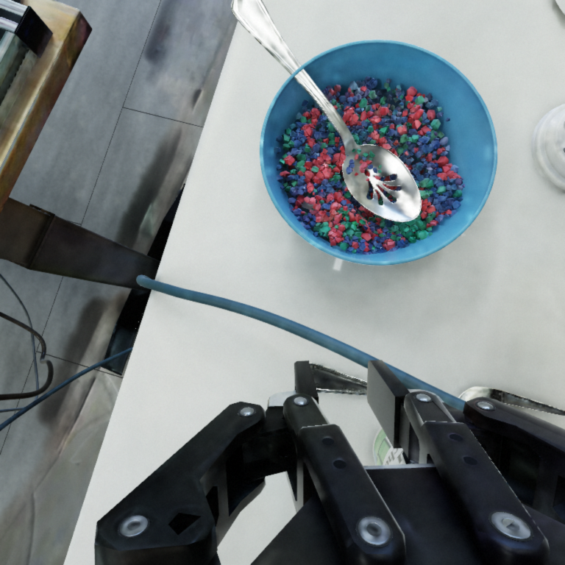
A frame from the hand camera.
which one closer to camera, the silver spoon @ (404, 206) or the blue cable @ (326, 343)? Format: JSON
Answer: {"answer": "blue cable"}
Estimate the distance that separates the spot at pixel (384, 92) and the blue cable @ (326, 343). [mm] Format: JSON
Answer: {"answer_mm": 223}
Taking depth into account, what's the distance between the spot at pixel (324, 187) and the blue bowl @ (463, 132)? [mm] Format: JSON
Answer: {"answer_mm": 119}
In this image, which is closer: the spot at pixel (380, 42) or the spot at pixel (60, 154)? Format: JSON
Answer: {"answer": "spot at pixel (380, 42)"}
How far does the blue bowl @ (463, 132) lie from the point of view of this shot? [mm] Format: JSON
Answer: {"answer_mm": 278}
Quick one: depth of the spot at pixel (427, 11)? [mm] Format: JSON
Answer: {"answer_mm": 344}
